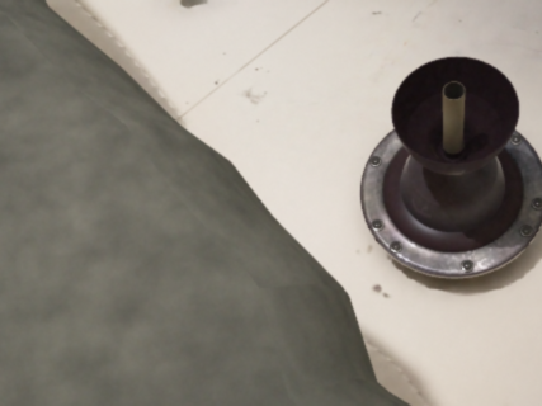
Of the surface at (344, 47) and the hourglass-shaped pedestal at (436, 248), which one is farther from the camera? The surface at (344, 47).
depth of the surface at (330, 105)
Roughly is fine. About 97 cm.
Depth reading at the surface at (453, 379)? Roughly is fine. About 81 cm.
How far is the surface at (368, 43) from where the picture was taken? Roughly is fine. About 99 cm.
